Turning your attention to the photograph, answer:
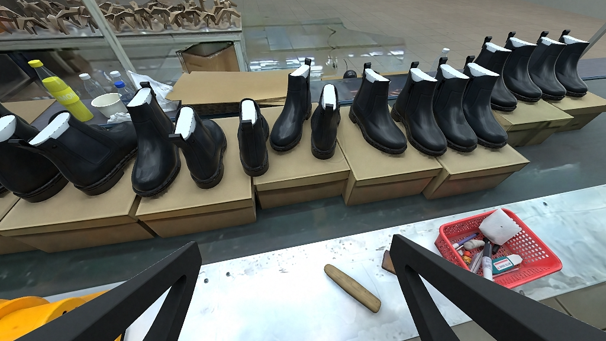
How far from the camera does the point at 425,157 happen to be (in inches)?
22.94

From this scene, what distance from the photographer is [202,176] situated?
18.30 inches

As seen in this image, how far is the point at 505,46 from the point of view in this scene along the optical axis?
0.825m

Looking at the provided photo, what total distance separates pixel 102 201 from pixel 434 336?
645mm

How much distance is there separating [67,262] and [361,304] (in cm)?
71.4

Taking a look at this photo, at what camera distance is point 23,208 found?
454mm

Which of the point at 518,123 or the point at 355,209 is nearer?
the point at 355,209

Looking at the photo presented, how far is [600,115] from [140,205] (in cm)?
189.7

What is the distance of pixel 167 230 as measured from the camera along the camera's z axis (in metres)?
0.521

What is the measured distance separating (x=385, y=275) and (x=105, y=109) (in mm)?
1171

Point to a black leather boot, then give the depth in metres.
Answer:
(300,108), 0.602 metres

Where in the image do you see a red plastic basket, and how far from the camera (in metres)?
(550, 263), 0.460 metres

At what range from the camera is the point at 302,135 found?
63.6 centimetres

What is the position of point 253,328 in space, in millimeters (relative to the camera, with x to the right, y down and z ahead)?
(-101, 322, 416)

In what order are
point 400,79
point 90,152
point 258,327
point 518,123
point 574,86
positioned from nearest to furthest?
point 258,327
point 90,152
point 518,123
point 574,86
point 400,79

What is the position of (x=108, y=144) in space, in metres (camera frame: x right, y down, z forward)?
(-0.471, -0.064, 0.492)

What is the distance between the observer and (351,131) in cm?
65.3

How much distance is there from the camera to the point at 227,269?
1.587 feet

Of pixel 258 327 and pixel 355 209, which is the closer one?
pixel 258 327
